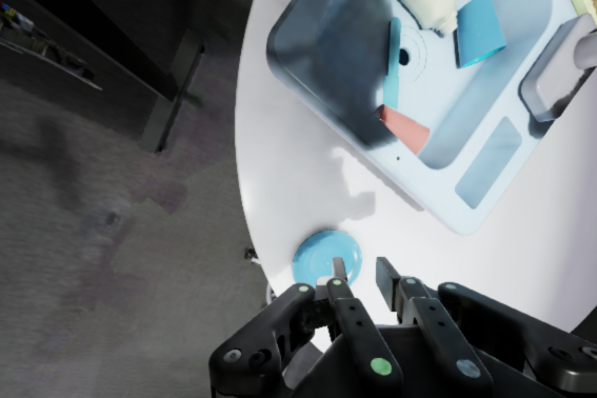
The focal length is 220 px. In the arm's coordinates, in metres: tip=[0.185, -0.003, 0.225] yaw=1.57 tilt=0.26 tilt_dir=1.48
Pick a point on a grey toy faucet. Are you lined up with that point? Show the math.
Grey toy faucet: pixel (544, 81)
Spot straight below the gripper: (314, 224)
Gap right in the picture ≈ 0.186 m
Gap up in the picture ≈ 0.149 m
Picture right, in the arm's axes = (cos(yaw), sin(yaw)) = (cos(1.57), sin(1.57)) = (0.001, 1.000)
Picture up, in the arm's axes = (-sin(yaw), cos(yaw)) = (-1.000, 0.001)
Move = gap right × picture right + gap up × picture up = 0.186 × (0.001, 1.000) + 0.149 × (-1.000, 0.001) = (-0.149, 0.186) m
New position = tip + move = (0.185, -0.003) + (-0.149, 0.186) = (0.036, 0.183) m
Distance to move = √((-0.149)² + 0.186²) = 0.238 m
Lined up (within 0.02 m)? 0.238 ≥ 0.02, so no
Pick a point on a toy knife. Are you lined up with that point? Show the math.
Toy knife: pixel (391, 85)
Spot straight below the gripper: (314, 224)
Gap right in the picture ≈ 0.077 m
Gap up in the picture ≈ 0.161 m
Picture right, in the arm's axes = (cos(yaw), sin(yaw)) = (cos(1.57), sin(1.57)) = (0.001, 1.000)
Picture up, in the arm's axes = (-sin(yaw), cos(yaw)) = (-1.000, 0.001)
Move = gap right × picture right + gap up × picture up = 0.077 × (0.001, 1.000) + 0.161 × (-1.000, 0.001) = (-0.161, 0.077) m
New position = tip + move = (0.185, -0.003) + (-0.161, 0.077) = (0.024, 0.074) m
Distance to move = √((-0.161)² + 0.077²) = 0.178 m
Lined up (within 0.02 m)? 0.178 ≥ 0.02, so no
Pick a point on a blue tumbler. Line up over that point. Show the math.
Blue tumbler: pixel (476, 37)
Spot straight below the gripper: (314, 224)
Gap right in the picture ≈ 0.157 m
Gap up in the picture ≈ 0.205 m
Picture right, in the arm's axes = (cos(yaw), sin(yaw)) = (cos(1.57), sin(1.57)) = (0.001, 1.000)
Picture up, in the arm's axes = (-sin(yaw), cos(yaw)) = (-1.000, 0.001)
Move = gap right × picture right + gap up × picture up = 0.157 × (0.001, 1.000) + 0.205 × (-1.000, 0.001) = (-0.205, 0.157) m
New position = tip + move = (0.185, -0.003) + (-0.205, 0.157) = (-0.020, 0.154) m
Distance to move = √((-0.205)² + 0.157²) = 0.258 m
Lined up before moving (within 0.02 m)? 0.258 ≥ 0.02, so no
